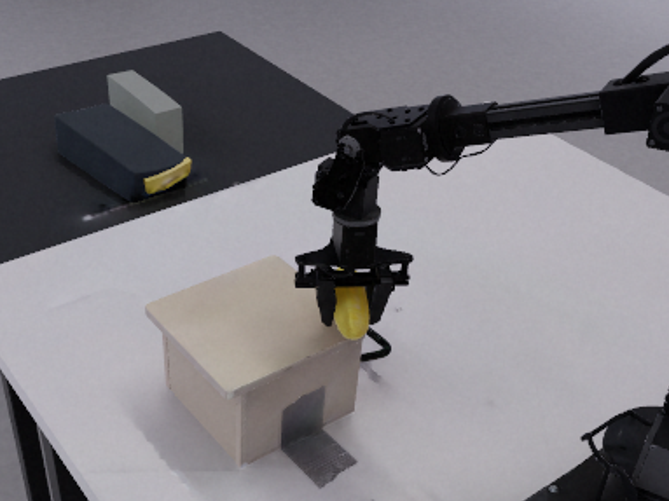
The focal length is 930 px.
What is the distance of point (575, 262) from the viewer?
3.807 ft

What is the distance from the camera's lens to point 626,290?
1117mm

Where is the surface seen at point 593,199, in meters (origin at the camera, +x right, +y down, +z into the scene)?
(0.348, -0.066, 1.291)

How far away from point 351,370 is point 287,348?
0.081 meters

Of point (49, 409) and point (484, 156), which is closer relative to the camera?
point (49, 409)

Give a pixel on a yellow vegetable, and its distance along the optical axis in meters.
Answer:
(350, 327), 0.793 meters

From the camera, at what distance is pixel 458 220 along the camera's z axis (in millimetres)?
1226

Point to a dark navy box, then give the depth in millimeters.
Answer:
(89, 137), 1378 millimeters

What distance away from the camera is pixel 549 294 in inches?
43.37

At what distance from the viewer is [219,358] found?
0.807m

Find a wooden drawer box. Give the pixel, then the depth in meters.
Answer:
(250, 348), 0.822 meters

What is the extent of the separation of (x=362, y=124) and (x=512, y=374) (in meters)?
0.375

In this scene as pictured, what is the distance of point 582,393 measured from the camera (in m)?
0.959

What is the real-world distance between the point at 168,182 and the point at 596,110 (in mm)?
815

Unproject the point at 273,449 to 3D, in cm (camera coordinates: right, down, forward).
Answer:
(-5.7, 18.7, 85.5)

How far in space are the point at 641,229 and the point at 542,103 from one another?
637 mm

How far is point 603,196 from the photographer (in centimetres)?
130.1

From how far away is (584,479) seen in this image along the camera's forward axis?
824mm
